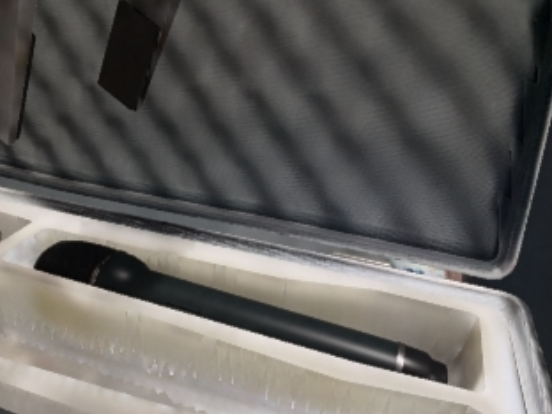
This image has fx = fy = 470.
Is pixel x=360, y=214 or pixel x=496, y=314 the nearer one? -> pixel x=496, y=314
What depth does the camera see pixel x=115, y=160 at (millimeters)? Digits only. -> 348
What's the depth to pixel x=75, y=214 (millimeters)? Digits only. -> 334
